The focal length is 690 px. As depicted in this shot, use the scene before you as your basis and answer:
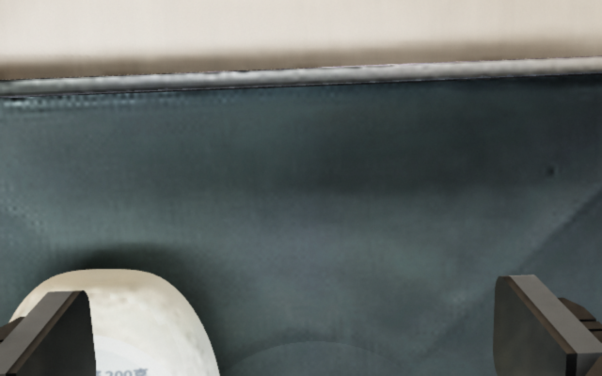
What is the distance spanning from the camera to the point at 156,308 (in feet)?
0.653

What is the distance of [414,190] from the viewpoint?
22.6 centimetres

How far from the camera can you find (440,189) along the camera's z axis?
0.741ft

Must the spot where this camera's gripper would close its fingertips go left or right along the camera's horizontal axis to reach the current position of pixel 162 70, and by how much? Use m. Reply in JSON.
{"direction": "left", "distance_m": 0.043}

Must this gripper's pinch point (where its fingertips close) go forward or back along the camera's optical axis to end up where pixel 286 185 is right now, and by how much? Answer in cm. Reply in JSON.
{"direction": "forward", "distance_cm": 7.6}

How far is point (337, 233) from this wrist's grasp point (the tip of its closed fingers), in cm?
8.3

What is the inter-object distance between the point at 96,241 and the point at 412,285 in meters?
0.106

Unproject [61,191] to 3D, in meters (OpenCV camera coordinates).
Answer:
(-0.077, 0.001, 0.223)

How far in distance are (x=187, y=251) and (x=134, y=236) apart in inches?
0.70

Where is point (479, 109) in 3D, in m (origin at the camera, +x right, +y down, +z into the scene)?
(0.056, -0.025, 0.219)

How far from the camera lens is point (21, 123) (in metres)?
0.218

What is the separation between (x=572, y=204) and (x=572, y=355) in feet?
0.436

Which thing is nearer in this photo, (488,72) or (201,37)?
(488,72)

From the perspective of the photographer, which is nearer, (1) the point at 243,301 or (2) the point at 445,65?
(2) the point at 445,65

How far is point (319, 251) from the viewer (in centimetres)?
23.0

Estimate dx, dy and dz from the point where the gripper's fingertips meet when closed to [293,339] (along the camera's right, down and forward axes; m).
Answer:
(-0.001, 0.025, 0.090)

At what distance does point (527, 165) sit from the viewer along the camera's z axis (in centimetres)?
22.4

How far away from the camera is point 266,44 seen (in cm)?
22.0

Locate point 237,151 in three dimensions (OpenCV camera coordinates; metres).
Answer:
(-0.020, -0.012, 0.221)

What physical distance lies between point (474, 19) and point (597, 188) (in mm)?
68

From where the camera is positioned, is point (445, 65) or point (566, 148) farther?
point (566, 148)

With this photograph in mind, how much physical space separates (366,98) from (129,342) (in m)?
0.102

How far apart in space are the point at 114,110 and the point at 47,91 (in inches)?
1.30

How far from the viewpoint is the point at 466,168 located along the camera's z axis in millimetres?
224

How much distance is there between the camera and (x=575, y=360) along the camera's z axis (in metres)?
0.105
